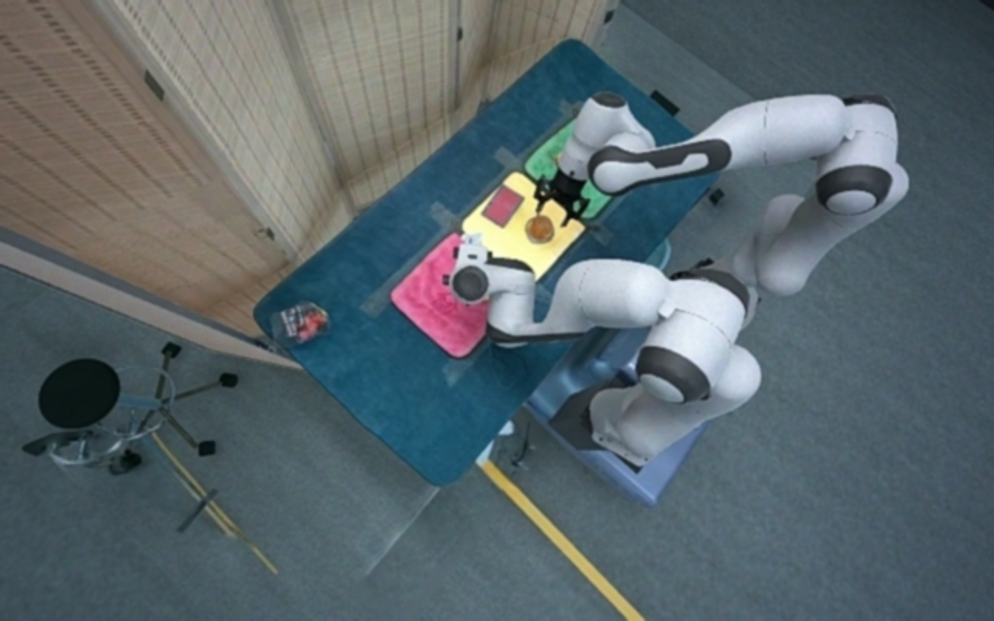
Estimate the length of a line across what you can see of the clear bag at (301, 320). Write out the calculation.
Real size ≈ 13.6 cm
Edges: (273, 332), (325, 312)
Size in pixels = √((325 - 273)² + (332 - 312)²) = 56 px
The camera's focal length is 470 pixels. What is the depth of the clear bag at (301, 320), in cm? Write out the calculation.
Depth = focal length · real size / size in pixels = 470 · 13.6 / 56 = 114.1 cm
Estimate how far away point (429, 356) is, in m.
1.29
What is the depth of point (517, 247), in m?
1.41
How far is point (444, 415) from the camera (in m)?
1.25
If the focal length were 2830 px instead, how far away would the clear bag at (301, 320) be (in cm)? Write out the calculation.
Depth = focal length · real size / size in pixels = 2830 · 13.6 / 56 = 687.3 cm
